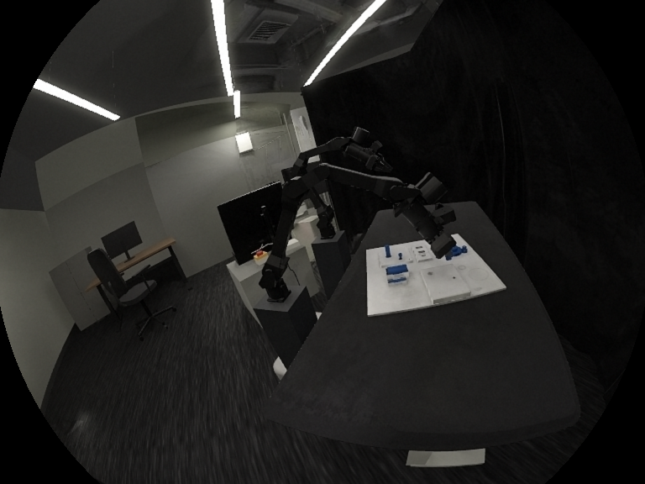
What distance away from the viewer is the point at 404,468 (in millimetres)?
559

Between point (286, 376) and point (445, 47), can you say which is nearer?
point (286, 376)

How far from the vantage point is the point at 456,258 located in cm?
64.6

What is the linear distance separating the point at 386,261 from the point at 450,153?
1369mm

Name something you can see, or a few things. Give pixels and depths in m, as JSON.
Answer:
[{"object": "white task board", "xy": [419, 283], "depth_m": 0.592}]

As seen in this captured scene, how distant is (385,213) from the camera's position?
1285 mm

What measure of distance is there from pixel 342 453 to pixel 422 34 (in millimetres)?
2694

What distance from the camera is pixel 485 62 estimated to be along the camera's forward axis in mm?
794

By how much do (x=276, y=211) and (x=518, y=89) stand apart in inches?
74.52

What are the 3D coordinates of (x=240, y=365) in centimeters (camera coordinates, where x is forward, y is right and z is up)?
(136.9, -58.1, -87.8)

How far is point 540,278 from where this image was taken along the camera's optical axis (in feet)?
2.981

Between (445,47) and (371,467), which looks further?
(445,47)

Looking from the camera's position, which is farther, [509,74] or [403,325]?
[509,74]

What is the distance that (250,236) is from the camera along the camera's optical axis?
172.6 cm

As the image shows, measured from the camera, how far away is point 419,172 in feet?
6.199

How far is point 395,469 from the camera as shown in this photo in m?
0.568

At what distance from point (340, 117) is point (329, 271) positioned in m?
1.621

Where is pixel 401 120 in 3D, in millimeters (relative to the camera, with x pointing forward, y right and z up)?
(1746, 711, 1088)
